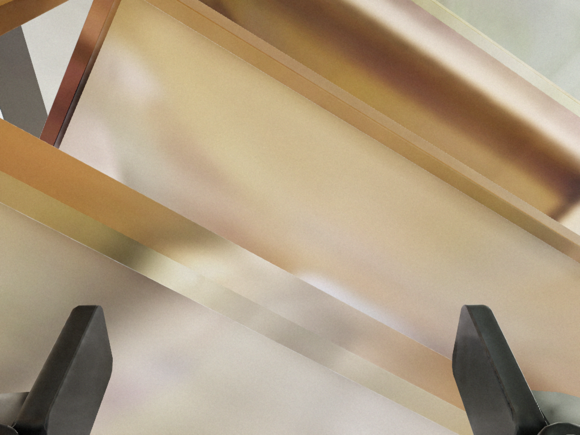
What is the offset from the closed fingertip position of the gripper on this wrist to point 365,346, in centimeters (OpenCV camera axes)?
(2.5, 1.7, 2.0)

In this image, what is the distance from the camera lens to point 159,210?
0.168 m

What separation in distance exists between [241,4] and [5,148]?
506 millimetres

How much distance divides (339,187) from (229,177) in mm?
79

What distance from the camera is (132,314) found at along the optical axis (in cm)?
19.3

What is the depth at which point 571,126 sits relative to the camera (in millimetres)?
643

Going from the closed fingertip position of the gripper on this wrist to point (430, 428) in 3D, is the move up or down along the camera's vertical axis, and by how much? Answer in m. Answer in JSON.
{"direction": "down", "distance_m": 0.054}

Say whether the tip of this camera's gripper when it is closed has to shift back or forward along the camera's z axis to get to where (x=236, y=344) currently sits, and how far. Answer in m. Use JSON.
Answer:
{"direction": "forward", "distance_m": 0.043}

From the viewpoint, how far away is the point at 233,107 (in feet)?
1.249

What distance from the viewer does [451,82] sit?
2.074 feet

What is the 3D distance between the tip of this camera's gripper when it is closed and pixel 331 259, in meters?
0.291

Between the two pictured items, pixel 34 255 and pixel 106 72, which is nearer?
pixel 34 255

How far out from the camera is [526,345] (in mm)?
466

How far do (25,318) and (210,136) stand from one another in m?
0.218

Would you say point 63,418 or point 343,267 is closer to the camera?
point 63,418

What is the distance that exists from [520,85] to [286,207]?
355 mm

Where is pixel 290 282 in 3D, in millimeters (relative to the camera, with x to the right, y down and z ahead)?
(0, 20, 176)

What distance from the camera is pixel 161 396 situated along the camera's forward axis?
0.215 metres

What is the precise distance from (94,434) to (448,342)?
1.053 feet

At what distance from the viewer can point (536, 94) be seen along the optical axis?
62.8 centimetres

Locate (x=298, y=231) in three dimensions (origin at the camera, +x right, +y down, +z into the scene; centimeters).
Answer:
(0.6, 1.0, 43.0)

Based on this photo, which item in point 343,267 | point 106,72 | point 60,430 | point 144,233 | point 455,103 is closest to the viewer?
point 60,430

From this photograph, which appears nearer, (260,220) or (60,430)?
(60,430)

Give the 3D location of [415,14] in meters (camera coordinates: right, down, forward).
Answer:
(0.132, -0.213, 0.597)

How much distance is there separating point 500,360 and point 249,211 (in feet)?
1.046

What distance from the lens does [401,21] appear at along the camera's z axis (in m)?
0.602

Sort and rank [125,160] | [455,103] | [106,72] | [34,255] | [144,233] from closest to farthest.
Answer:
[144,233], [34,255], [106,72], [125,160], [455,103]
